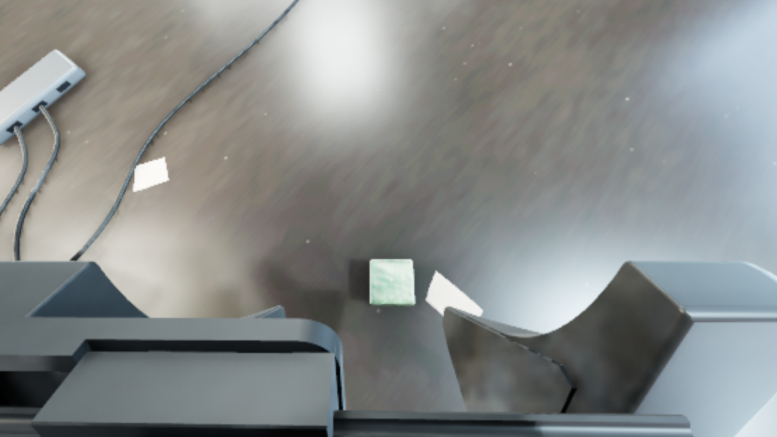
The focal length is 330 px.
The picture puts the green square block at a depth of 0.225 m.
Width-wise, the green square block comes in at 0.030 m.
